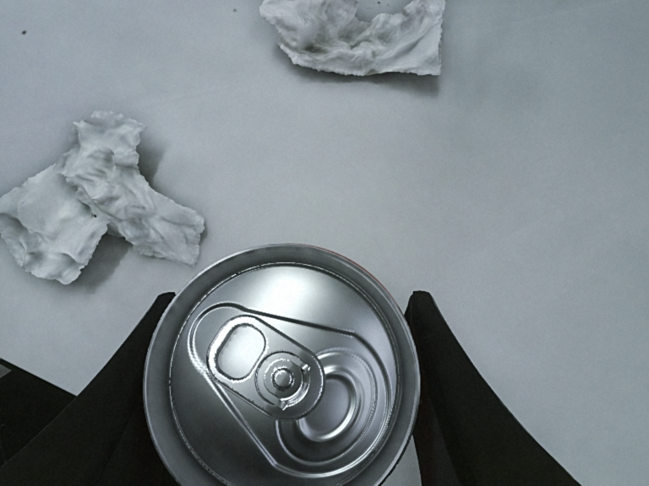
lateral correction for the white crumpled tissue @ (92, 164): 4.6 inches to the left.
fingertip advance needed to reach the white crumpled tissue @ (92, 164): 5.4 inches.
